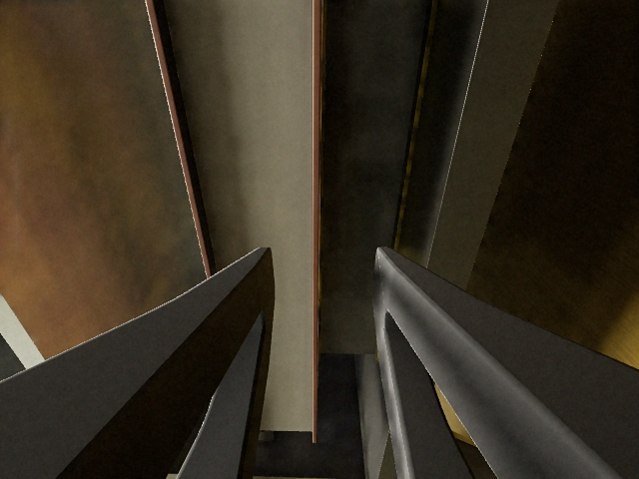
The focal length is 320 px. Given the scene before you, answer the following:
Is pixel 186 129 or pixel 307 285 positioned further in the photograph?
pixel 307 285

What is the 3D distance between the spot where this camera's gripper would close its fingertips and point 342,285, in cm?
10.2

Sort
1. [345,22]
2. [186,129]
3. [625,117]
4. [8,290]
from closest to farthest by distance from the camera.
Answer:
[186,129] → [345,22] → [8,290] → [625,117]

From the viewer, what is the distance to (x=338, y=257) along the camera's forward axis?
166 millimetres

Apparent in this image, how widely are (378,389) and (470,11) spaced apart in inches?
7.66

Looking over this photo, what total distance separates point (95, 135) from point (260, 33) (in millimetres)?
182

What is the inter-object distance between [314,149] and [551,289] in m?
0.228

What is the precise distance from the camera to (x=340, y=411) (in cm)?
29.7

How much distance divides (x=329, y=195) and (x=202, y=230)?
0.065 meters

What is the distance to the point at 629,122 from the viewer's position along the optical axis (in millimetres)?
172

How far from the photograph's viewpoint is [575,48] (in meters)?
0.211

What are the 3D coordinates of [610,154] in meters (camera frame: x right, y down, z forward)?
(0.167, -0.049, 0.184)

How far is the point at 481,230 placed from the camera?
106mm

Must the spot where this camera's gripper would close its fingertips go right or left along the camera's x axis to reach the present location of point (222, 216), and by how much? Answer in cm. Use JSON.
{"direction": "left", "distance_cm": 3.3}

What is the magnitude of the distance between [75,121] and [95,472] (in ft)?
0.755

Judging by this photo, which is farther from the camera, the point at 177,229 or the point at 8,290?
the point at 177,229

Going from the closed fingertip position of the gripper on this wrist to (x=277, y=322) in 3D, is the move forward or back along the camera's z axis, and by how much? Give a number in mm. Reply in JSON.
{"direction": "forward", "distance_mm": 56}

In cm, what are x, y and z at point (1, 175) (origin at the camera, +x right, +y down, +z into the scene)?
(-14.5, -2.9, 14.6)

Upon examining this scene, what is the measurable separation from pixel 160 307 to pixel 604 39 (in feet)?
0.891

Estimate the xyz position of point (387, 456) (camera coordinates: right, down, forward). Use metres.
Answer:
(0.040, 0.126, 0.185)

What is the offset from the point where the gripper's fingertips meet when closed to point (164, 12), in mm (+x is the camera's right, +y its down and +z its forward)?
(-38, -61, 0)

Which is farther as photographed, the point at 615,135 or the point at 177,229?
the point at 177,229

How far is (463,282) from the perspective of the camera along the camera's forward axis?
0.118 metres

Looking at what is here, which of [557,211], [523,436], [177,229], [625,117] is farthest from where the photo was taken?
[177,229]

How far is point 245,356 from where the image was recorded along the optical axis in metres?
0.061

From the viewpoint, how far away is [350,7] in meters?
0.112

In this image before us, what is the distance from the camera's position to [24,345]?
16.5cm
